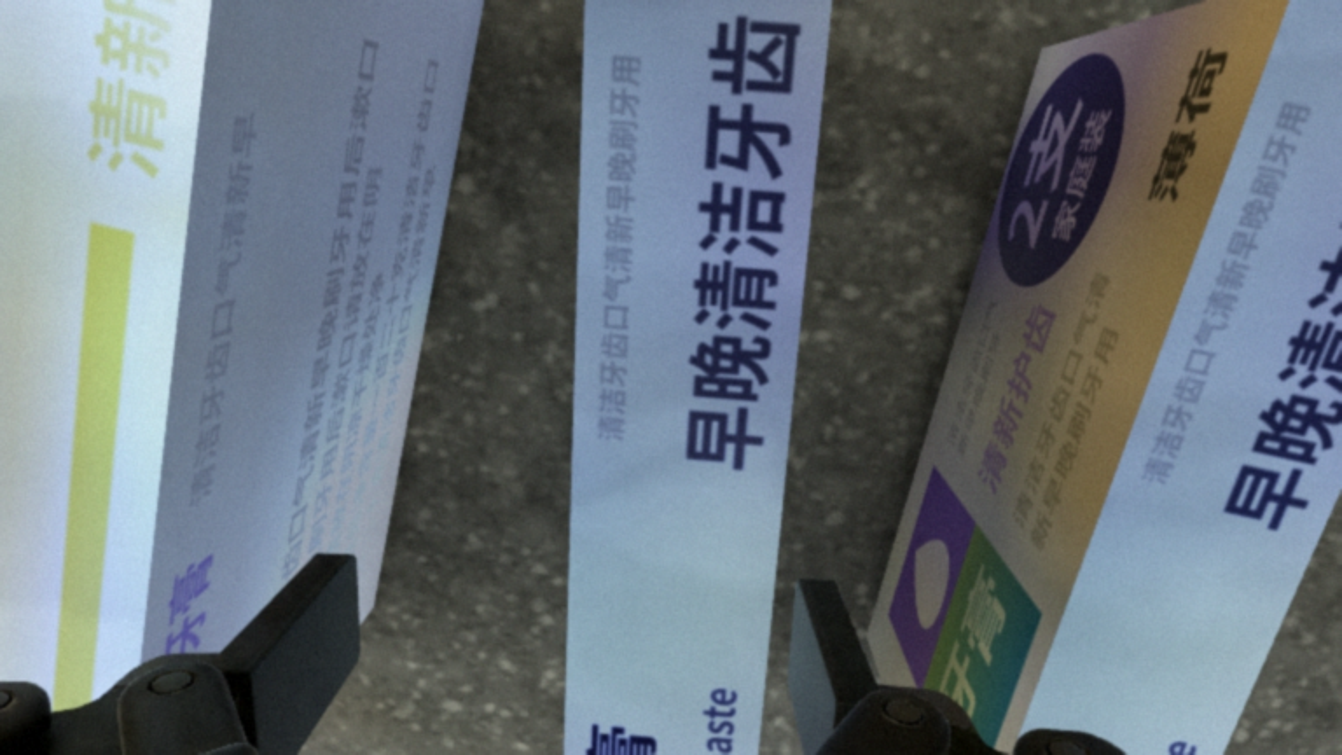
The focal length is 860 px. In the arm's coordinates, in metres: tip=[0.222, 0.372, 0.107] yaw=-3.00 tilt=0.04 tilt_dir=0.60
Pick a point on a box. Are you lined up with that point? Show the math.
Box: at (698, 561)
Going straight down, the gripper lands at: (606, 510)
Gap right in the picture ≈ 0.021 m
Gap up in the picture ≈ -0.012 m
Picture right, in the arm's axes = (cos(yaw), sin(yaw)) = (cos(-3.00), sin(-3.00)) = (-0.990, -0.141)
Picture up, in the arm's axes = (-sin(yaw), cos(yaw)) = (0.141, -0.990)
Move = gap right × picture right + gap up × picture up = 0.021 × (-0.990, -0.141) + (-0.012) × (0.141, -0.990) = (-0.022, 0.009) m
Target = tip + move = (0.222, 0.372) + (-0.022, 0.009) = (0.200, 0.381) m
Length of the move = √((-0.022)² + 0.009²) = 0.024 m
Lined up (within 0.02 m)? 0.024 ≥ 0.02, so no
